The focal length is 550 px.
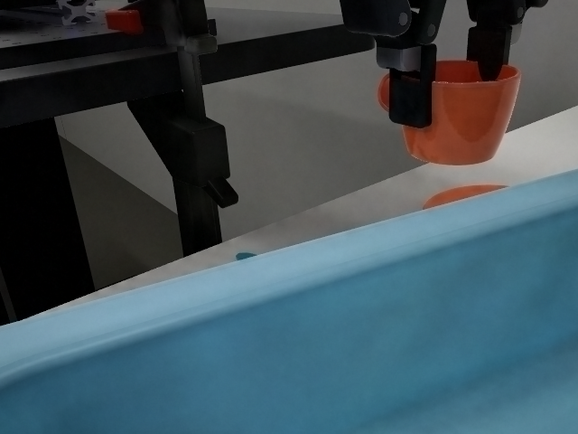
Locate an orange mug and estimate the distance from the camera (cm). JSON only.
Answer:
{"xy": [473, 138], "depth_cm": 25.5}

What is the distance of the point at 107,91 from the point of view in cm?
34.7

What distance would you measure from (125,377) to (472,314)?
0.316ft

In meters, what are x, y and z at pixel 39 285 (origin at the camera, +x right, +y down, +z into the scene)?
(-0.219, 0.060, 0.492)

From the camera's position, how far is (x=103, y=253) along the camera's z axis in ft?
5.767

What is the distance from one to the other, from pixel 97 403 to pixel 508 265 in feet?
0.372

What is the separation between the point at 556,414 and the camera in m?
0.164

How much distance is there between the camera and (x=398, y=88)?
10.14 inches

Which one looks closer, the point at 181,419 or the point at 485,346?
the point at 181,419

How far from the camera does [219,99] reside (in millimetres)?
1483

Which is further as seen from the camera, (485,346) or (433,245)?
(485,346)

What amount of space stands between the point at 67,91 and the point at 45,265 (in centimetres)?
21.2

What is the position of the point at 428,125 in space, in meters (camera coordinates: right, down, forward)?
(0.065, -0.042, 0.255)

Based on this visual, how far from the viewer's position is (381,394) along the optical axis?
6.11 inches

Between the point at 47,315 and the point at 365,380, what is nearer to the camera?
the point at 47,315

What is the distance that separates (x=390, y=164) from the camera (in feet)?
3.391

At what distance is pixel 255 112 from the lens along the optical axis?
4.455 feet

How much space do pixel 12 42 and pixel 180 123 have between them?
4.57 inches
